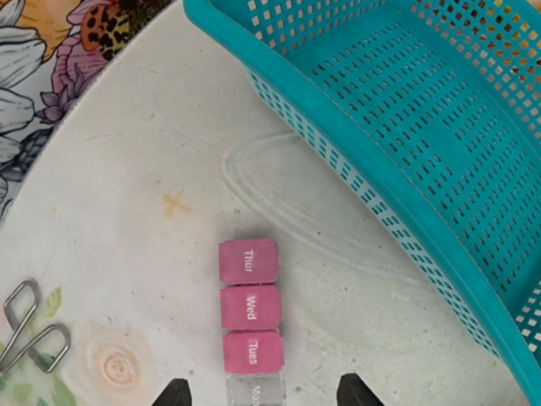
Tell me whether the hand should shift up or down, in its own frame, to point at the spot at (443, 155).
up
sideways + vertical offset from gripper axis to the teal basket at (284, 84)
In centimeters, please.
right by 1.0 centimetres and up by 9.1 centimetres
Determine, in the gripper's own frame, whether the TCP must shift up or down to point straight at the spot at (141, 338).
down
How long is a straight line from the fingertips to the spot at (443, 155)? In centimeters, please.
23.0 centimetres
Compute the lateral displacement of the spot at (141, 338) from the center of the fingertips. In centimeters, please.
left by 9.0 centimetres
